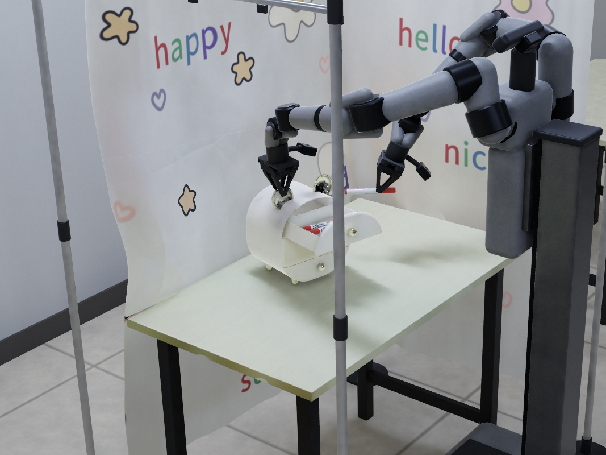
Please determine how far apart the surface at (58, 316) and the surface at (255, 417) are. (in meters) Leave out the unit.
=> 0.99
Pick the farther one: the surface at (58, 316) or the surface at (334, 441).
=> surface at (58, 316)
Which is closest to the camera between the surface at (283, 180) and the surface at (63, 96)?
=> surface at (283, 180)
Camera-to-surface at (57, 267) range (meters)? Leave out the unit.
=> 4.32
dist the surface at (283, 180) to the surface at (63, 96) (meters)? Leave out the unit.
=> 1.47
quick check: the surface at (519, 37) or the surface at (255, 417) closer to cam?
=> surface at (519, 37)
